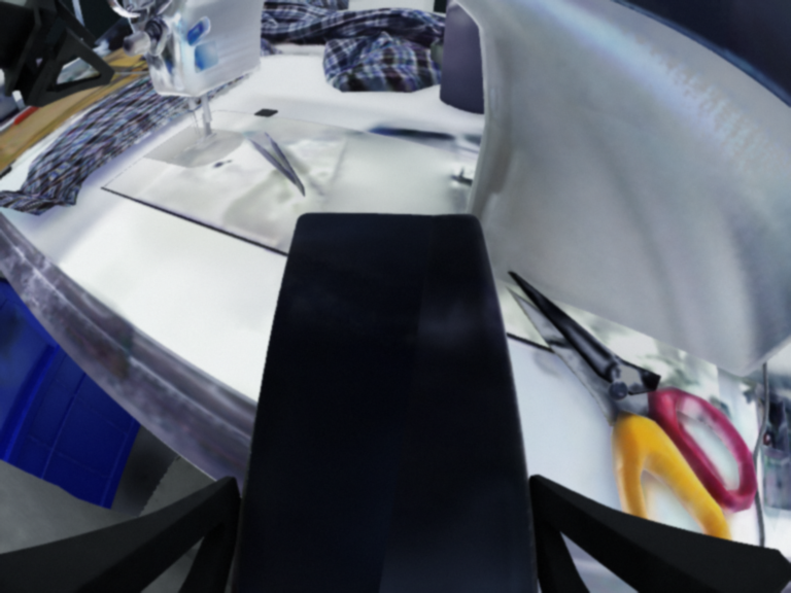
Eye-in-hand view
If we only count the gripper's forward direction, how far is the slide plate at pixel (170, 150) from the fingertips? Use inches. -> 11 inches in the pointing direction.
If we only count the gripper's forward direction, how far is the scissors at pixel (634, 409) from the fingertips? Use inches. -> 2 inches in the pointing direction.
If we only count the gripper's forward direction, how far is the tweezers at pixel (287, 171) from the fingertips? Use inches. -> 8 inches in the pointing direction.
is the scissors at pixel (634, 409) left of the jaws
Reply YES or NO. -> NO.
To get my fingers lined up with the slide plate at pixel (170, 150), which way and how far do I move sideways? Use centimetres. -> Close to 22 centimetres to the left.
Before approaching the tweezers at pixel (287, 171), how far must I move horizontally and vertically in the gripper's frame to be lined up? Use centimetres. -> The gripper should go 7 centimetres to the left and 12 centimetres up.
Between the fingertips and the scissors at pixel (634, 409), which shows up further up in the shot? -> The scissors at pixel (634, 409) is further up in the shot.
